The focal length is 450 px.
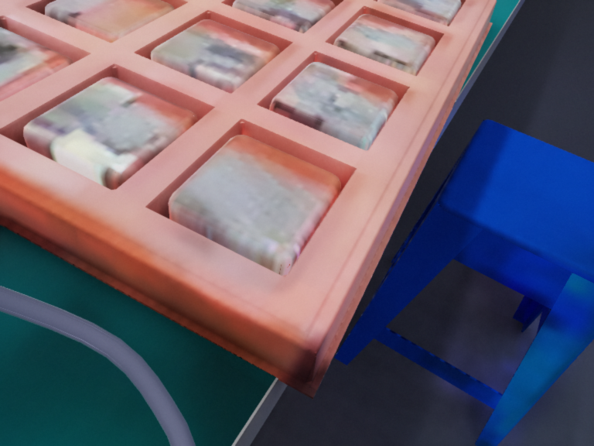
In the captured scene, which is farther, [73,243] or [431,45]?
[431,45]

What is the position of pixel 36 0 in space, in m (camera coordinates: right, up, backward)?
(-0.134, 0.115, -0.233)

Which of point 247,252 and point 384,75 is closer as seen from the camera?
point 247,252

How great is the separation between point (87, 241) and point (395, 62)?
18.2cm

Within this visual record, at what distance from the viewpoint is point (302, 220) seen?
0.522 feet

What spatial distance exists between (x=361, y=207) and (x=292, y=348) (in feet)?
0.197

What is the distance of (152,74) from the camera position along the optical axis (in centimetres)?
20.4

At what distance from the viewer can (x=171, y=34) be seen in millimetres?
233

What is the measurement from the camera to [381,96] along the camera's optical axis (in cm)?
22.0

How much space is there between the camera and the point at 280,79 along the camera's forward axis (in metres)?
0.217

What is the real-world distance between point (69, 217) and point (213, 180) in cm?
4.9

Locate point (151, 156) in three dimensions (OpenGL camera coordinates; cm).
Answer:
(-5.5, 2.5, -17.2)

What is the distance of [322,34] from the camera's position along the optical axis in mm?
254

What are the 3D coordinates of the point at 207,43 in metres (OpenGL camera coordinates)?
(-0.045, 0.091, -0.230)

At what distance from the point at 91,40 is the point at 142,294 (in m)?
0.136

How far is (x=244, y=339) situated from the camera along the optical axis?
0.140 m

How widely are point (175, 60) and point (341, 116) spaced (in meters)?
0.084

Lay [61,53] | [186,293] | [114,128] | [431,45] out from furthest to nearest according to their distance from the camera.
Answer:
1. [431,45]
2. [61,53]
3. [114,128]
4. [186,293]

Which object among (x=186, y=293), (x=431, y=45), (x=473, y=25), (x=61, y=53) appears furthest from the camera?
(x=473, y=25)

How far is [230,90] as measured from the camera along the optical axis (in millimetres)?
212

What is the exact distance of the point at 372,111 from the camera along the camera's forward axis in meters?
0.211
